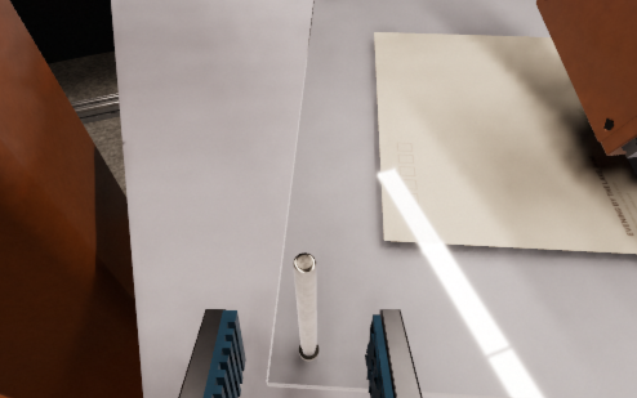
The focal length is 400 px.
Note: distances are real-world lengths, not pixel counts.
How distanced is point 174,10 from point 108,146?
40.61 inches

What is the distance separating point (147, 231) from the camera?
0.192 m

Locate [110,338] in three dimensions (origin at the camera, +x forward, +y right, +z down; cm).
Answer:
(32.3, -16.9, 11.3)

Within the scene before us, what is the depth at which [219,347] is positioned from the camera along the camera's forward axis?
0.337 ft

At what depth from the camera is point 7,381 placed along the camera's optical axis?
318 millimetres

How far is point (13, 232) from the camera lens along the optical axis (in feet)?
0.686

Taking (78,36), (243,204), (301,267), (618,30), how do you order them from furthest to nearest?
(78,36) > (243,204) > (618,30) > (301,267)

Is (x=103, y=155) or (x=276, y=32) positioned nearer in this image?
(x=276, y=32)

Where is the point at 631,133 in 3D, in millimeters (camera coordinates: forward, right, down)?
(155, 119, -25)

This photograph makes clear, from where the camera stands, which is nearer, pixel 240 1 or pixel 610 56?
pixel 610 56

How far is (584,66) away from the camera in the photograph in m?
0.174

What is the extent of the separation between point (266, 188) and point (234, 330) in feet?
0.357

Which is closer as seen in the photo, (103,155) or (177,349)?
(177,349)

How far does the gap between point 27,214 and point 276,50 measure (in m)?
0.185

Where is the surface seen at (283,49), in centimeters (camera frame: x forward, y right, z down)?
(29.0, -2.6, -10.8)

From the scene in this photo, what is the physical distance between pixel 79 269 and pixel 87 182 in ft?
0.221

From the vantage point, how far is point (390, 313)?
0.112 metres

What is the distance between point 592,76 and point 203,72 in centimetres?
22.1

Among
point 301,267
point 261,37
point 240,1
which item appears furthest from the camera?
point 240,1

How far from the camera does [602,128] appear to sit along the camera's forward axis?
0.552ft

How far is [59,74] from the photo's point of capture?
144.8cm

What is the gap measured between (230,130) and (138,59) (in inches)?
4.12

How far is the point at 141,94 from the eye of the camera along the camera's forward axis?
25.7cm
